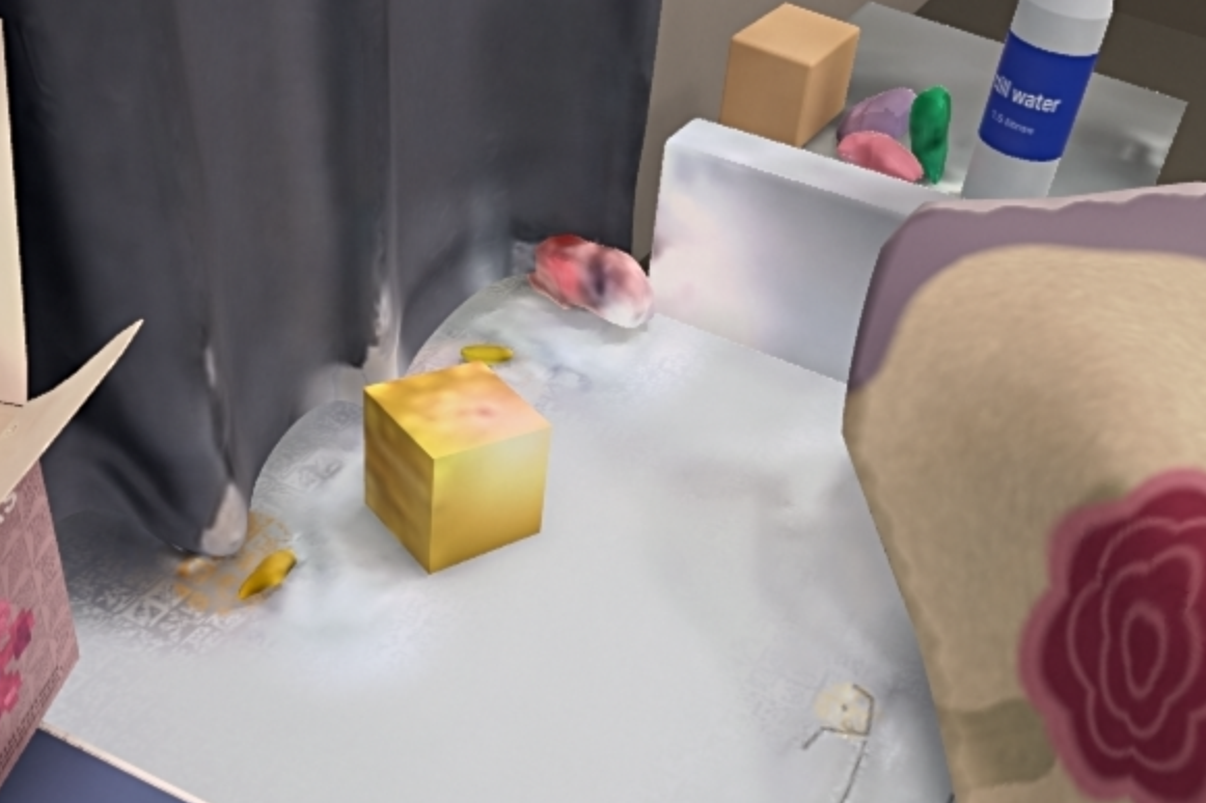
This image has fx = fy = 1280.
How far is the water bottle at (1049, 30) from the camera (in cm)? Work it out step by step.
Real span ≈ 7.4 cm
Opposite edges: (1012, 18), (1100, 47)
Span in pixels = √((1100 − 1012)² + (47 − 18)²) = 93 px
Depth = focal length × real span / span in pixels = 1280 × 7.4 / 93 = 101.8 cm
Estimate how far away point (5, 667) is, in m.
0.358
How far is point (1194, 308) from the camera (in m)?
0.789
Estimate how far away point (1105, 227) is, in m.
0.882
